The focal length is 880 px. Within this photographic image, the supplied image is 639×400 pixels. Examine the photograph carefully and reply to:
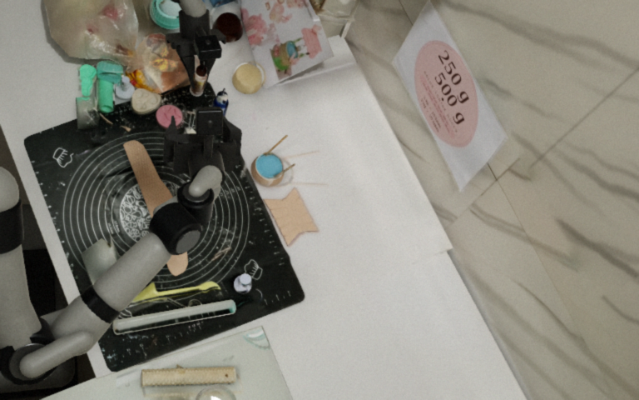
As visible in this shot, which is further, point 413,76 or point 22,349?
point 413,76

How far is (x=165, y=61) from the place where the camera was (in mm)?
1835

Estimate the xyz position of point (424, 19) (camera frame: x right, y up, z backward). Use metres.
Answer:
(0.200, 0.343, -1.671)

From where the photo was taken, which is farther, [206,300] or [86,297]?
[206,300]

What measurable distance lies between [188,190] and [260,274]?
40.2 cm

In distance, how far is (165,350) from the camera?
1.626 metres

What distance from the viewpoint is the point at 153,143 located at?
1.778 meters

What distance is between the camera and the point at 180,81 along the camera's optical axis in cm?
182.2

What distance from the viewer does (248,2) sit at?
1942 mm

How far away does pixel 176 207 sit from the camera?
1339mm

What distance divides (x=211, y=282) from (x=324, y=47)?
1.803 feet

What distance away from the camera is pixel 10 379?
50.68 inches

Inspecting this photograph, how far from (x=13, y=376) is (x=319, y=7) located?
971mm

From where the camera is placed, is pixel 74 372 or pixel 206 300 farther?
pixel 74 372

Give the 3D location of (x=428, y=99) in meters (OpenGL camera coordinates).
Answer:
(0.218, 0.200, -1.749)

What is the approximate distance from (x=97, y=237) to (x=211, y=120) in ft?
1.418

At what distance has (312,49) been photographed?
1.862 meters

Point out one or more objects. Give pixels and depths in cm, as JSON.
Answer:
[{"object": "whitish rolling pin", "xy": [139, 320], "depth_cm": 160.6}, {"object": "cream round container", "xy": [245, 72], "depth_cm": 186.1}, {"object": "beige textured strip", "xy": [136, 149], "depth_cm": 176.1}]
